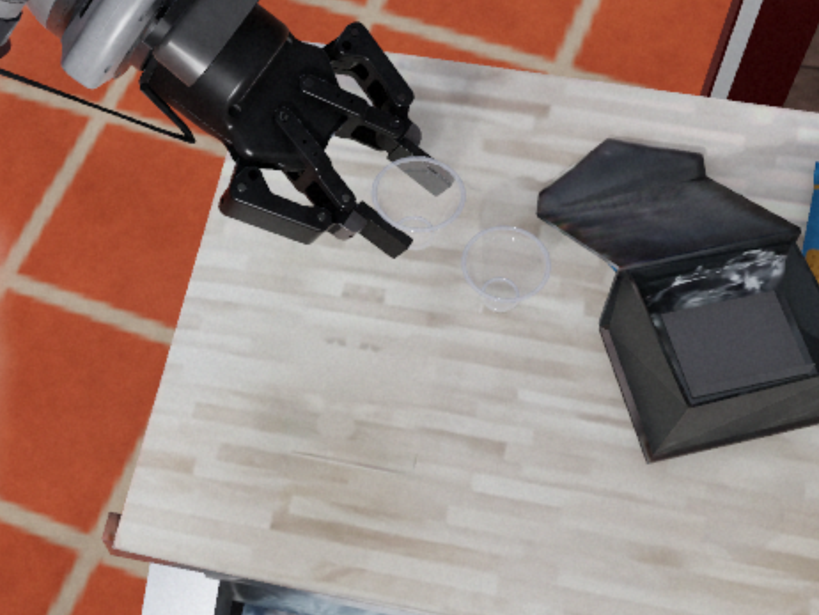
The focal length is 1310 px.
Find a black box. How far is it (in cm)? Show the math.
Position in the image: (635, 217)
Edges: (599, 332), (797, 244)
Apparent span = √((797 − 599)² + (332 − 244)²) = 217 px
Real span ≈ 12.3 cm
Distance from the camera = focal length × real span / apparent span = 1310 × 12.3 / 217 = 74.3 cm
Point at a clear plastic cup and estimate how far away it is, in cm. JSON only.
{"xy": [442, 201], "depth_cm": 75.7}
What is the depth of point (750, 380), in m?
0.728
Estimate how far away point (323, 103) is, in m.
0.734
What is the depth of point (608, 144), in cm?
85.8
